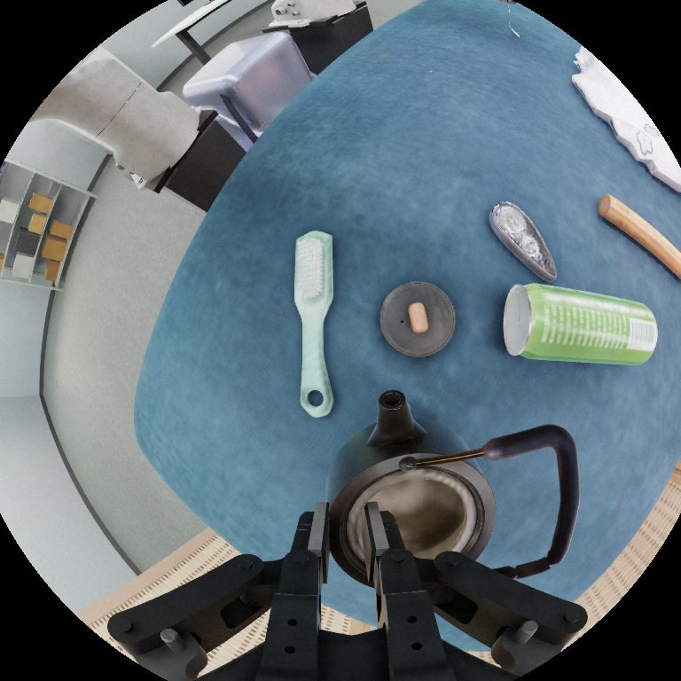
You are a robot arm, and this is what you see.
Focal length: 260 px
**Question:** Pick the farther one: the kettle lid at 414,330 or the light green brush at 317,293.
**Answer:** The light green brush.

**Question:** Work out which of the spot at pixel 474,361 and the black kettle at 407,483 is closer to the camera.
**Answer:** The black kettle at 407,483.

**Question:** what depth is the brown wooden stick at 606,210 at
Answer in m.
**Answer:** 0.141 meters.

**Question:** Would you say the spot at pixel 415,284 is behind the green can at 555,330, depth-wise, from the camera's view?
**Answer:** Yep.

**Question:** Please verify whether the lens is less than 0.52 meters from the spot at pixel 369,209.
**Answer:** Yep.

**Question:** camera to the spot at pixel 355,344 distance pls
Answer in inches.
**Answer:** 8.5 inches.

